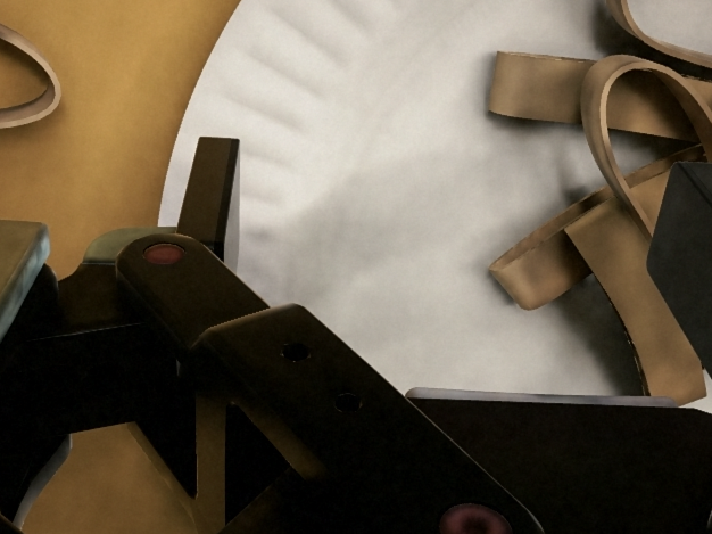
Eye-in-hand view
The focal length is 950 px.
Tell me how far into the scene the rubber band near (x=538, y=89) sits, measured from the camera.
199 mm
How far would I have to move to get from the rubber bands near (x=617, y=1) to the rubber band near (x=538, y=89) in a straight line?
23 mm
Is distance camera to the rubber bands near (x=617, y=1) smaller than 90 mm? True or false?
false
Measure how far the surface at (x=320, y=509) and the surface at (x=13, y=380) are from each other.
48 mm
